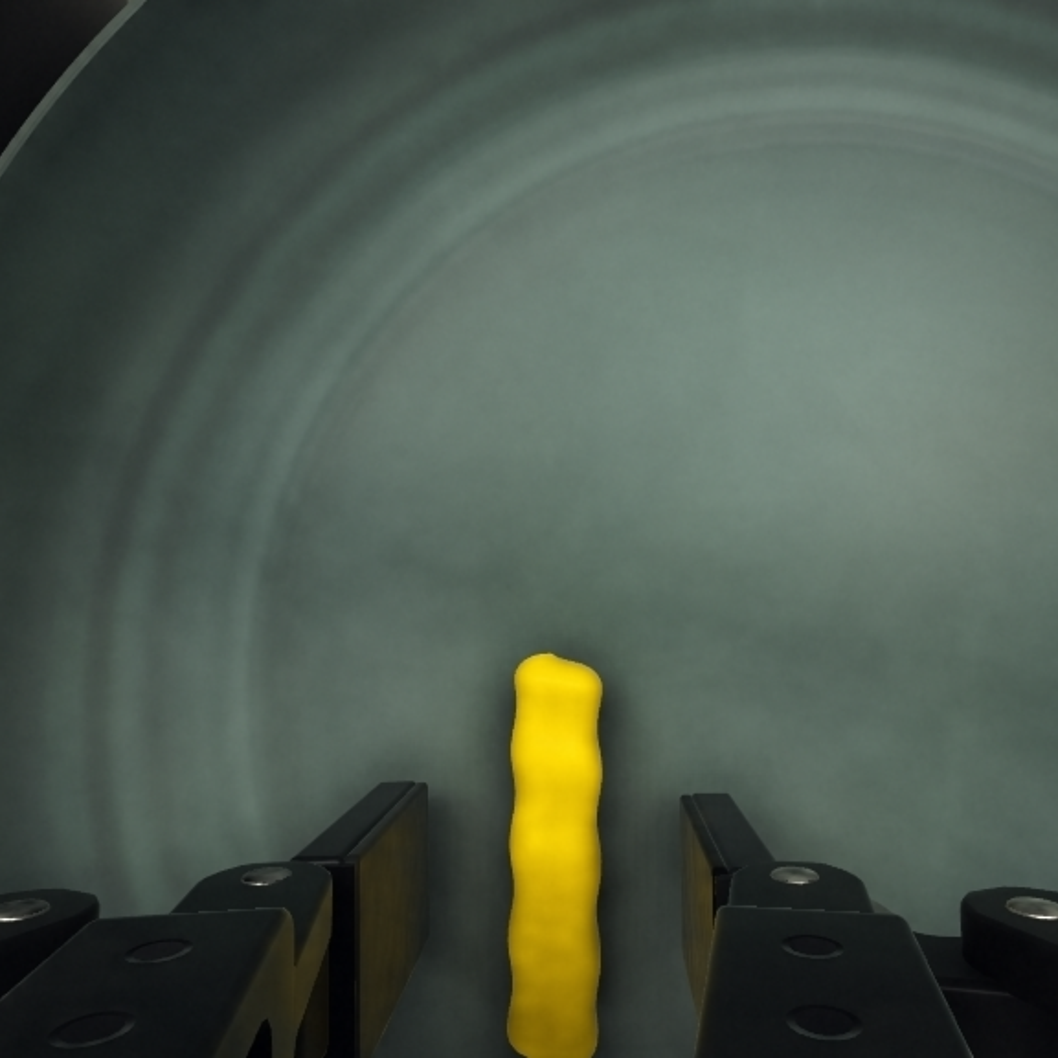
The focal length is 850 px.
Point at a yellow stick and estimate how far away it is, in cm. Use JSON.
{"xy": [564, 1005], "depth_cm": 11.1}
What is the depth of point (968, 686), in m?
0.128
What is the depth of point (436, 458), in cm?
13.1
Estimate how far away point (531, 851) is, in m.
0.112
